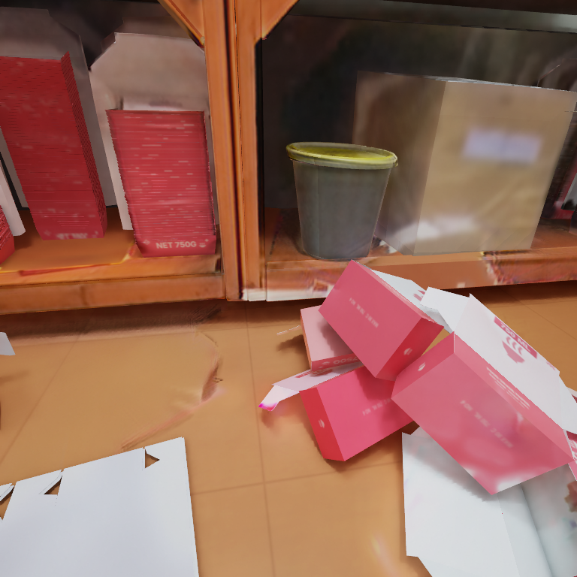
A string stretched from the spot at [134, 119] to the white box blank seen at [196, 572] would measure 748 mm.
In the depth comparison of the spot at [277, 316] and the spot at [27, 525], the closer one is the spot at [27, 525].
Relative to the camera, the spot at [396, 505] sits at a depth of 474 mm.
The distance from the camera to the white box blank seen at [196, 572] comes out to 395 mm.
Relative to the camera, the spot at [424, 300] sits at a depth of 475 mm.
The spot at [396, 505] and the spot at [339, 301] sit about 309 mm from each other.
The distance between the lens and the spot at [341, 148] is 904 mm.
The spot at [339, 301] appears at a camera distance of 572 mm.
